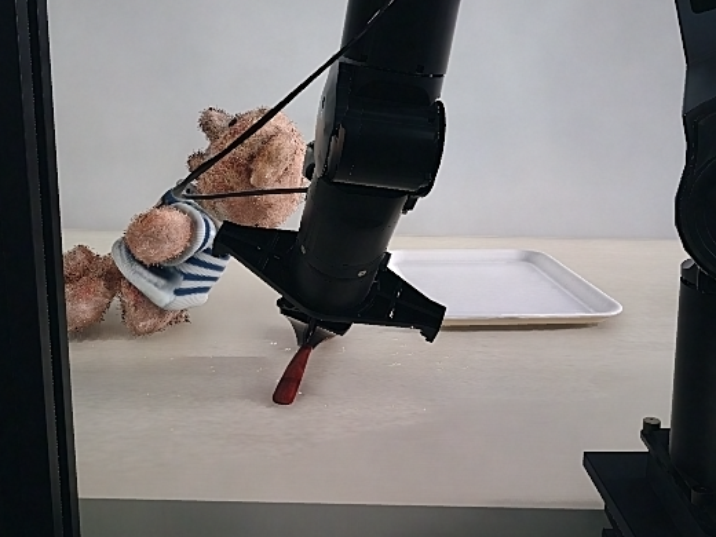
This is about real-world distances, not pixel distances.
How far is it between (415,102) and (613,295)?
0.481 metres

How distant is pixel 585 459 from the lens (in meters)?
0.438

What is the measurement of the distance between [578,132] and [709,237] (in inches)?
31.48

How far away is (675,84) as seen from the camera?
42.34 inches

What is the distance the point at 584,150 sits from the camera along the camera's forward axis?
109.2 centimetres

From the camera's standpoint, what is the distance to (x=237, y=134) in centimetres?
66.9

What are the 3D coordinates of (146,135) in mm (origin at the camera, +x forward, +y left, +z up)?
(1097, 277, 174)

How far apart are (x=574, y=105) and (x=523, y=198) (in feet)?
0.448

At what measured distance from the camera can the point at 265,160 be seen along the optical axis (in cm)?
64.1

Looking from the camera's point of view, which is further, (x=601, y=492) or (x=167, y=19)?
(x=167, y=19)

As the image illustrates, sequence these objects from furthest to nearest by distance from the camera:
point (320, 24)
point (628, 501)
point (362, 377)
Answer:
point (320, 24), point (362, 377), point (628, 501)

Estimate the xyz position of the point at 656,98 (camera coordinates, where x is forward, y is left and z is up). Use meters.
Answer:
(1.079, -0.385, 0.219)

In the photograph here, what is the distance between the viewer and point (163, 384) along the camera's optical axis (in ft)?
1.933

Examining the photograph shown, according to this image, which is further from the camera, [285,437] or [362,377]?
[362,377]

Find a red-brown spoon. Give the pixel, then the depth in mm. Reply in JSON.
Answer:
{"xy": [289, 387], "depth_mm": 569}

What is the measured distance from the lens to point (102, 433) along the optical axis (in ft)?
1.681

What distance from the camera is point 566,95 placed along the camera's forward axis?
1080mm

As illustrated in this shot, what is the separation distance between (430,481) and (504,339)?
25.7 cm
